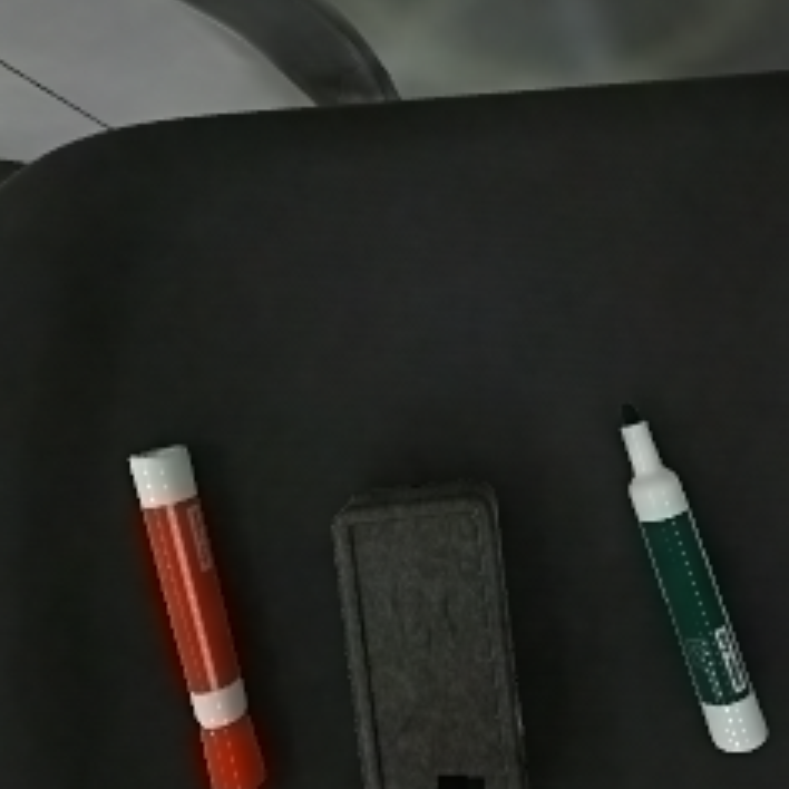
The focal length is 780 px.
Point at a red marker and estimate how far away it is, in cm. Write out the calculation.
Pixel: (172, 556)
Endpoints: (157, 450), (227, 721)
Span in the image = √((227 - 157)² + (721 - 450)²) = 280 px
Actual span ≈ 9.2 cm
Depth = focal length × actual span / span in the image = 780 × 9.2 / 280 = 25.6 cm
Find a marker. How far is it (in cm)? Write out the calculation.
Pixel: (660, 523)
Endpoints: (627, 404), (746, 752)
Span in the image = √((746 - 627)² + (752 - 404)²) = 368 px
Actual span ≈ 11.7 cm
Depth = focal length × actual span / span in the image = 780 × 11.7 / 368 = 24.8 cm
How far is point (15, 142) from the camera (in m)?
0.90
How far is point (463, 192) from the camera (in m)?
0.26
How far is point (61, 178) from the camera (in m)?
0.27
